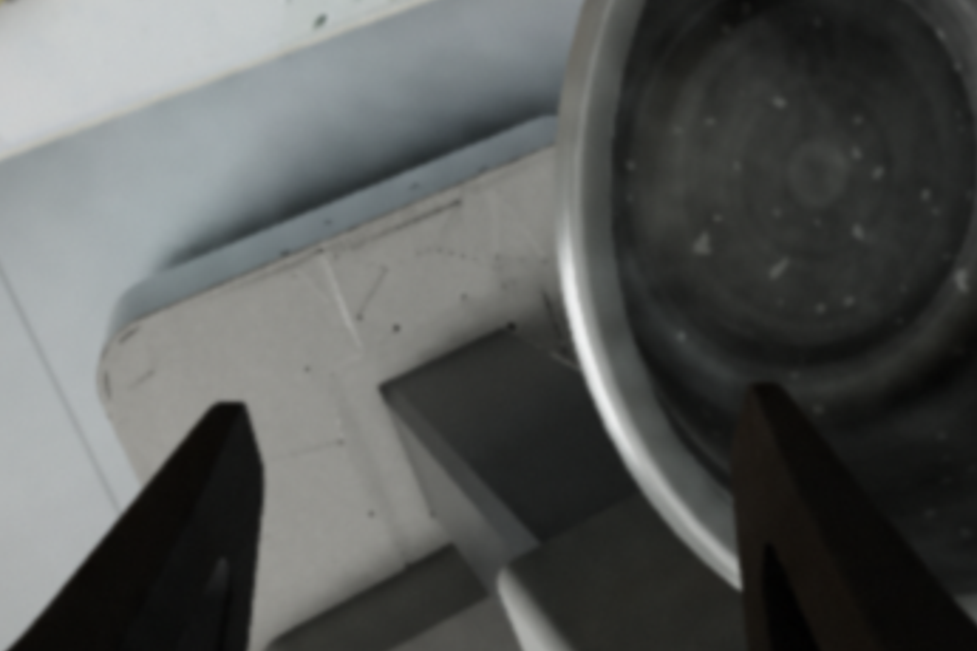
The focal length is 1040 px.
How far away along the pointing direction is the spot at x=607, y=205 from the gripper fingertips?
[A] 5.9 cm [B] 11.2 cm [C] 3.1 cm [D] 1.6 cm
[A]

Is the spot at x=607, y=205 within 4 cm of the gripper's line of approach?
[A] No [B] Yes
[B]

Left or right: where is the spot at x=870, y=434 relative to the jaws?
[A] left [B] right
[B]

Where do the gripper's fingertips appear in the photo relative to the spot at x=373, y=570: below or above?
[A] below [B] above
[B]

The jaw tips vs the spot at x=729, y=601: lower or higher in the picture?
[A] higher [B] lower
[A]

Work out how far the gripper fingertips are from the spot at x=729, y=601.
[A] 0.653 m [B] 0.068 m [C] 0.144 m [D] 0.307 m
[D]

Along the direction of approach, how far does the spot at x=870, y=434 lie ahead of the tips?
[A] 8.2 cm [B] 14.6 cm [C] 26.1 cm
[A]

